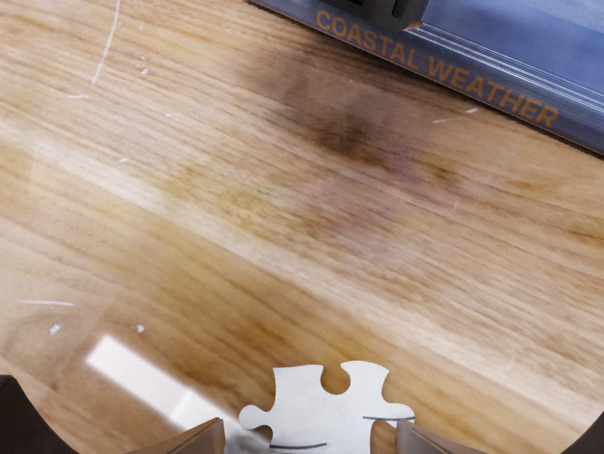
The depth at the spot at column 509, row 180 is 7.8 inches.
The depth at the spot at column 466, row 112 is 8.6 inches.
The depth at the spot at column 574, row 399 is 6.2 inches.
